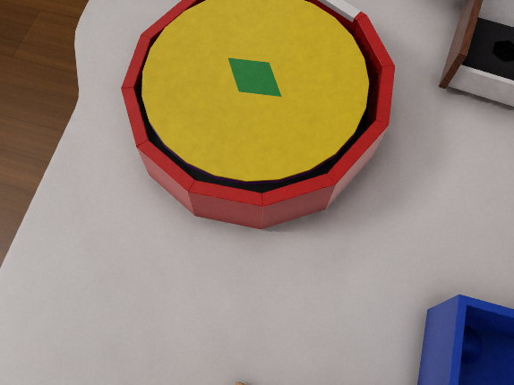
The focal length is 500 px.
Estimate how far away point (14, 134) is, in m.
1.170
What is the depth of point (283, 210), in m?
0.265
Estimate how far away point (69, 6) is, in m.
1.325
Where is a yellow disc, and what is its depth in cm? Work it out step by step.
Location: (263, 74)
Endpoints: (142, 87), (368, 87)
Apparent size = 368 - 142 = 226 px
True size ≈ 12.5 cm
Distance from the camera = focal length * true size / apparent size = 500 * 12.5 / 226 = 27.7 cm
